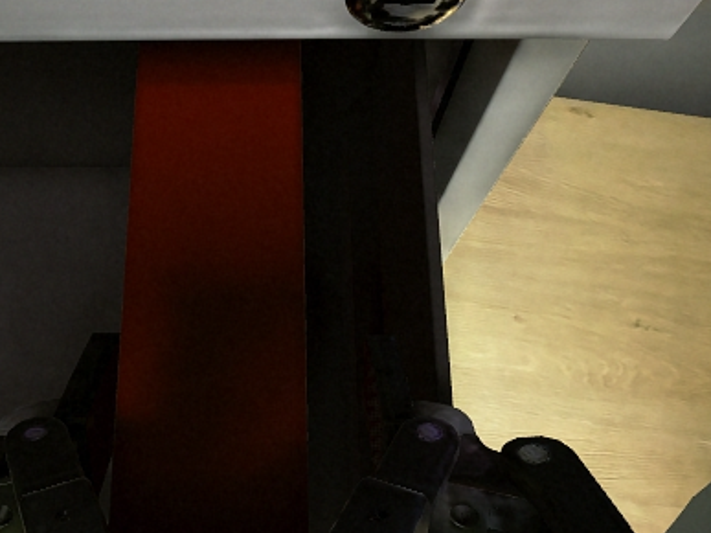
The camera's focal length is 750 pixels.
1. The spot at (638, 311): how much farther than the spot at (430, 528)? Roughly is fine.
around 0.67m
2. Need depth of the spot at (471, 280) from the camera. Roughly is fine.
around 0.81m
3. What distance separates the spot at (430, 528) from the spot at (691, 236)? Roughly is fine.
around 0.79m
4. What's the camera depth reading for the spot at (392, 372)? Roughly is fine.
around 0.17m
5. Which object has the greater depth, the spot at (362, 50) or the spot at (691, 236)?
the spot at (691, 236)
